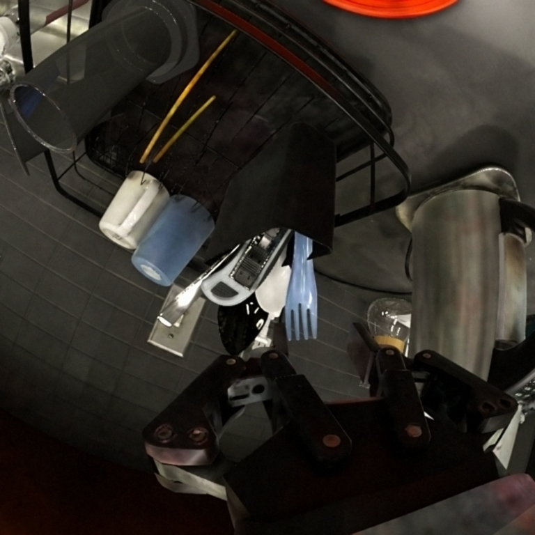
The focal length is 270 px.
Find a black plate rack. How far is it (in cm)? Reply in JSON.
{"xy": [283, 55], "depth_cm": 9.8}
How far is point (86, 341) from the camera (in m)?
0.364
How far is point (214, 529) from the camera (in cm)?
25.6
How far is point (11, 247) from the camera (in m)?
0.320
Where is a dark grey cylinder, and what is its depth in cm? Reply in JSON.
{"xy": [78, 86], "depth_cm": 9.9}
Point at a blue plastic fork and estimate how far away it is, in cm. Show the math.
Pixel: (307, 290)
Edges: (287, 285), (316, 285)
Span in the image = 316 - 287 = 29 px
Physical span ≈ 2.4 cm
Depth = focal length × physical span / span in the image = 270 × 2.4 / 29 = 22.3 cm
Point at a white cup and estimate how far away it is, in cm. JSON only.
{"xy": [136, 206], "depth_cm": 31.7}
